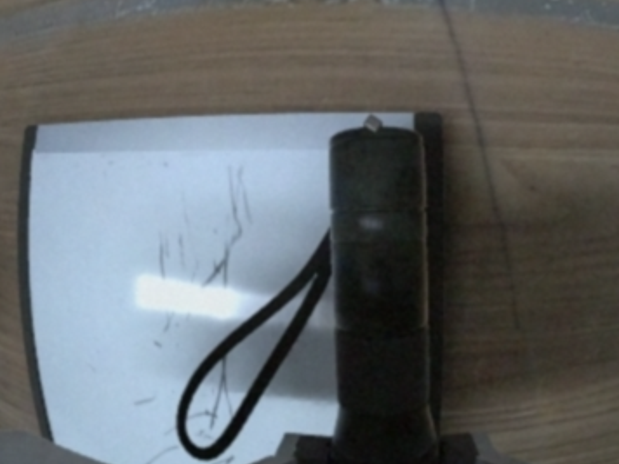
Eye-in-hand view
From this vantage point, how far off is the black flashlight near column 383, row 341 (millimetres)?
95
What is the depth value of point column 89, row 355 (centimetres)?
18.0
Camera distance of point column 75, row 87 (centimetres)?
19.0
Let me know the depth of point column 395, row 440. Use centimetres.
9.4
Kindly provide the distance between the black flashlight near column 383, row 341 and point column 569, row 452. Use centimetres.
14.6
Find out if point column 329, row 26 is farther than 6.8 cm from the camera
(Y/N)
Y.
